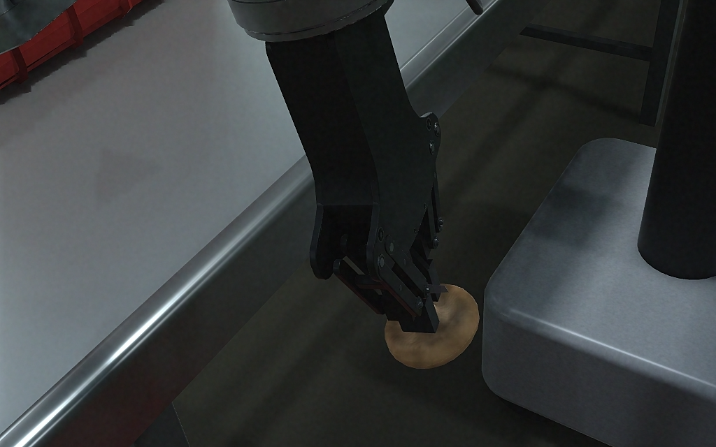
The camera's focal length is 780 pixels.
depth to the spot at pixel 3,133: 61.7 centimetres.
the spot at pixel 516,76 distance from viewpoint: 204.4 centimetres.
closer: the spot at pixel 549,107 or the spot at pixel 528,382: The spot at pixel 528,382.
